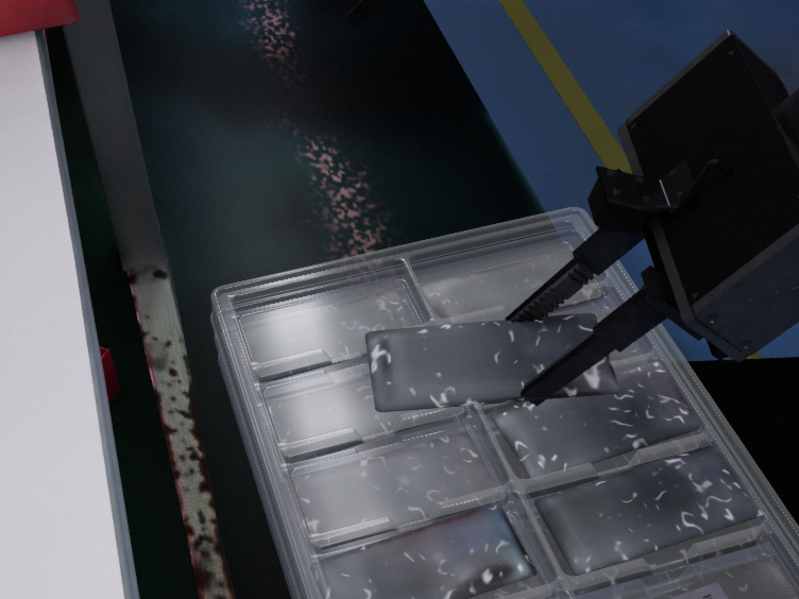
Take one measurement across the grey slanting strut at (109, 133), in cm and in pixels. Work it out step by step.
True size ≈ 3.6 cm
Endpoints: (89, 138), (137, 127)
Apparent size = √((137 − 89)² + (138 − 127)²) = 49 px
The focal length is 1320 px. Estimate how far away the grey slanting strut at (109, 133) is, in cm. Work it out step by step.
Distance from the camera = focal length × true size ÷ apparent size = 1320 × 3.6 ÷ 49 = 97.0 cm
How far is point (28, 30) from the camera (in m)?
0.537
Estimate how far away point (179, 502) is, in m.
0.909
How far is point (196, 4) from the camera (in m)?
1.387
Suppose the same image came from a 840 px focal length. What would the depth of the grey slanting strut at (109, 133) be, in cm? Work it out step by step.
Distance from the camera = focal length × true size ÷ apparent size = 840 × 3.6 ÷ 49 = 61.7 cm
